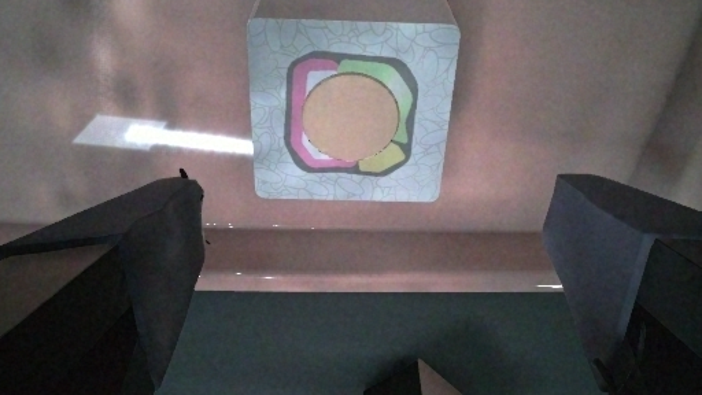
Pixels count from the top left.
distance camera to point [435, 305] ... 0.18 m
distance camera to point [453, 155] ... 0.15 m
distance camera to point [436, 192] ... 0.13 m
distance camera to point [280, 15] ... 0.11 m
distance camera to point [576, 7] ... 0.13 m
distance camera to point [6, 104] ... 0.14 m
